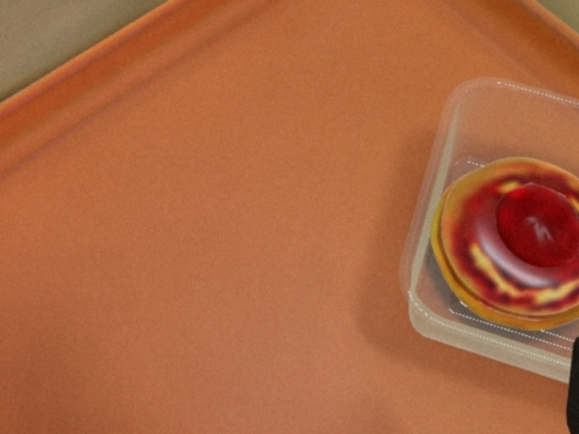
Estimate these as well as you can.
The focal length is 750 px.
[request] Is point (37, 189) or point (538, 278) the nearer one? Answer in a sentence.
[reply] The nearer to the camera, of point (37, 189) and point (538, 278), is point (538, 278).
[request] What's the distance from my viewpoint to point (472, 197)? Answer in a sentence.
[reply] Looking through the camera, point (472, 197) is about 187 millimeters away.
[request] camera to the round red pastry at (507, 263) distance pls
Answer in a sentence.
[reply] The round red pastry at (507, 263) is at a depth of 179 millimeters.
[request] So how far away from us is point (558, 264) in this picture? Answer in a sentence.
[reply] The z-distance from the camera to point (558, 264) is 178 millimeters.
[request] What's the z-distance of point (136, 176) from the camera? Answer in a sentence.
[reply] From the viewpoint of this photo, point (136, 176) is 208 millimeters away.
